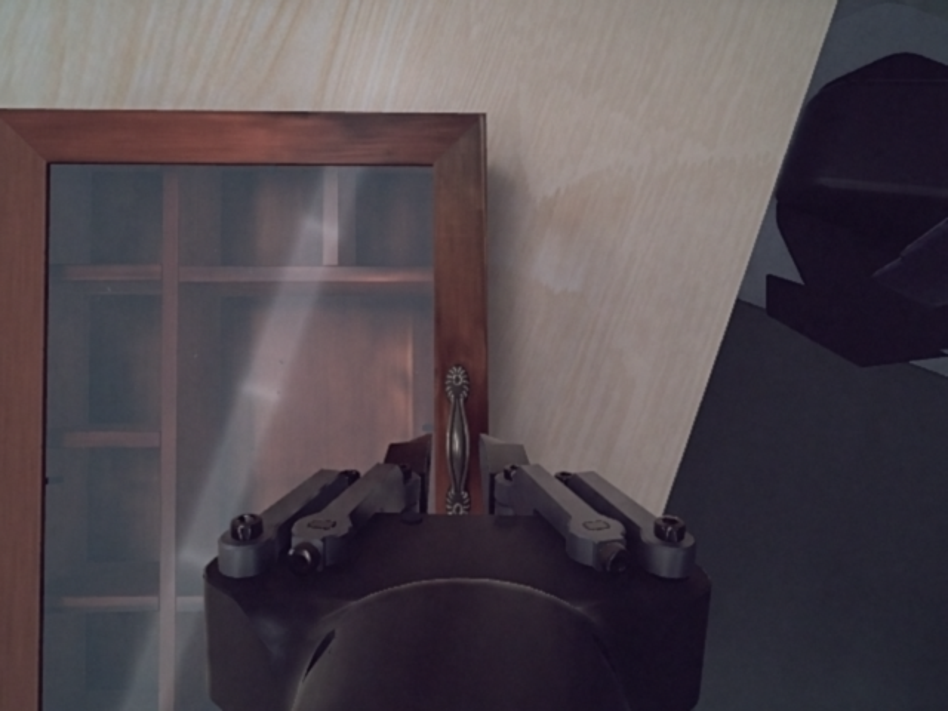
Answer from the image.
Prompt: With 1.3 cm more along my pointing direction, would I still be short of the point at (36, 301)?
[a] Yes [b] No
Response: [a]

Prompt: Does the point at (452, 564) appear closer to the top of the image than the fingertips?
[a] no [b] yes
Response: [a]

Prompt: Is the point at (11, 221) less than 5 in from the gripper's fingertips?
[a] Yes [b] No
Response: [b]

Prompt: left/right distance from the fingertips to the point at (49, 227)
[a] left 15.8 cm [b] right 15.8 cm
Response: [a]

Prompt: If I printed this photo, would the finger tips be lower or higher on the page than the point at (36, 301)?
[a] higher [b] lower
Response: [b]

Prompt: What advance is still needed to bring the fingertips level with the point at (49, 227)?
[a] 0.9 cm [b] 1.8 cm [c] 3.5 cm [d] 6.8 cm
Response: [c]

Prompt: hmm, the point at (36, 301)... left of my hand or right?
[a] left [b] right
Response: [a]

